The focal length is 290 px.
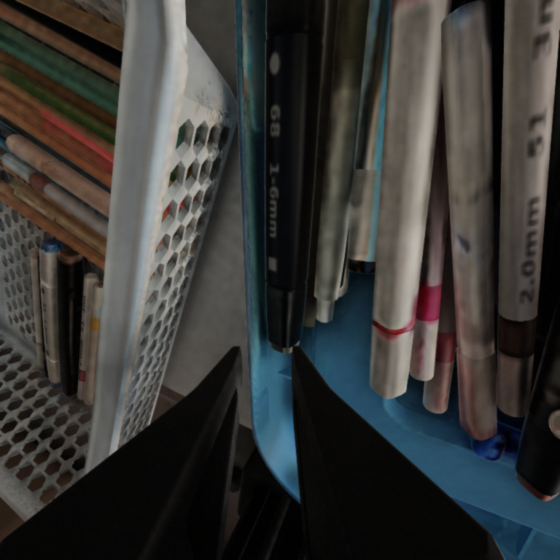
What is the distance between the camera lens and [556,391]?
87 mm

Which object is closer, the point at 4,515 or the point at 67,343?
the point at 67,343

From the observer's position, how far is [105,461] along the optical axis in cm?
5.0

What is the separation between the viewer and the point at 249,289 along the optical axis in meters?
0.131

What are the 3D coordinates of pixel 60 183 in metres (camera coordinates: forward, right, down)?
(0.164, -0.125, -0.055)

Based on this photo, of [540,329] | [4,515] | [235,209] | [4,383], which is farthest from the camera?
[4,515]

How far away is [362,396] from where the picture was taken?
142 millimetres

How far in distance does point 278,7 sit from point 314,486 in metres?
0.139

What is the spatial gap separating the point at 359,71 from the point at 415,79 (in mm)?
23

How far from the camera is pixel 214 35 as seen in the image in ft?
0.412

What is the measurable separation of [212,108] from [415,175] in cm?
7.1

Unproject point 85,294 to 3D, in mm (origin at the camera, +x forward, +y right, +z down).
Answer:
(208, -140, 10)

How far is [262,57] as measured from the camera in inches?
4.14

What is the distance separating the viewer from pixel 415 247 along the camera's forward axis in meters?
0.091

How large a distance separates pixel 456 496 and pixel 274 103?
0.188 m

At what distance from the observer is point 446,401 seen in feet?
0.395

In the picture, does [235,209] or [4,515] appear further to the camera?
[4,515]
